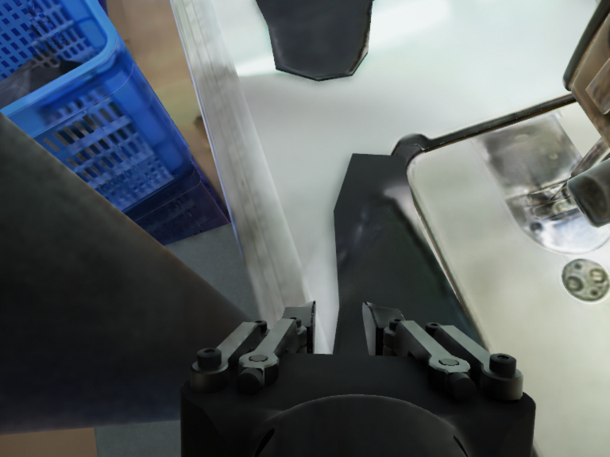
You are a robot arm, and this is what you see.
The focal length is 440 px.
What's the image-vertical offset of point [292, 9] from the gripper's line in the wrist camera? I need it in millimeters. 204 mm up
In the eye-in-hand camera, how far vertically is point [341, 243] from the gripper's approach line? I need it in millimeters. 26 mm up
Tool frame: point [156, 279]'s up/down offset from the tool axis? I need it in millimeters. 12 mm up
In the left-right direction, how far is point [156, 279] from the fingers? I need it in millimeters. 99 mm to the left
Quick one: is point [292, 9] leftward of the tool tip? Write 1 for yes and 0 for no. 1
